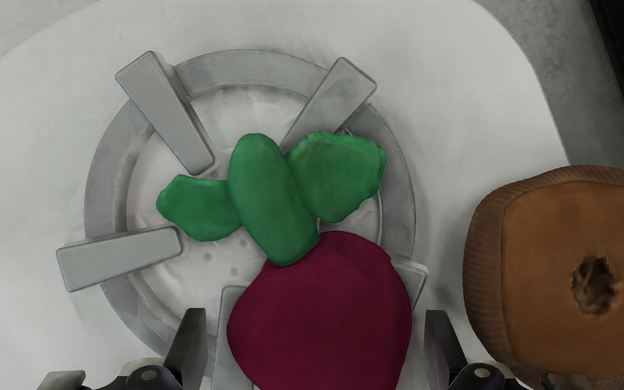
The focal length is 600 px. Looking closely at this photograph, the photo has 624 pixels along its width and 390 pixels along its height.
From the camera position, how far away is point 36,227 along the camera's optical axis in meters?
0.25

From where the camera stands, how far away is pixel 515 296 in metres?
0.18

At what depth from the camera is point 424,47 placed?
23.4 centimetres

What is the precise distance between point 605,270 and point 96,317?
0.20 m

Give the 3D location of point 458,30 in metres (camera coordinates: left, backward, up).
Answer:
(-0.056, -0.233, 0.063)

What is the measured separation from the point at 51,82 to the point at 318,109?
0.12 metres

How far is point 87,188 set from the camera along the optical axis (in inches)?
9.38

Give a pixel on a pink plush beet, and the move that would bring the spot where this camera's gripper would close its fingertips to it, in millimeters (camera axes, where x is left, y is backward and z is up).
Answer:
[300,307], offset (6, 23, 9)

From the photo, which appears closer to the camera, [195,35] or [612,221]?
[612,221]

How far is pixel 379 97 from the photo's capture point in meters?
0.24

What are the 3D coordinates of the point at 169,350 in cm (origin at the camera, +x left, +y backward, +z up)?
(4.2, -17.9, -4.6)

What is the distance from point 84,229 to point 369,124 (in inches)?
4.96

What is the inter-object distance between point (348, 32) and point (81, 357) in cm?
17.5

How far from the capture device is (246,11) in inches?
9.40

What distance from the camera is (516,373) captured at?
7.47 inches

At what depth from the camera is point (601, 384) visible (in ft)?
0.60

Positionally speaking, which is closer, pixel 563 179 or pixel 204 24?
pixel 563 179

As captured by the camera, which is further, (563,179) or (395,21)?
(395,21)
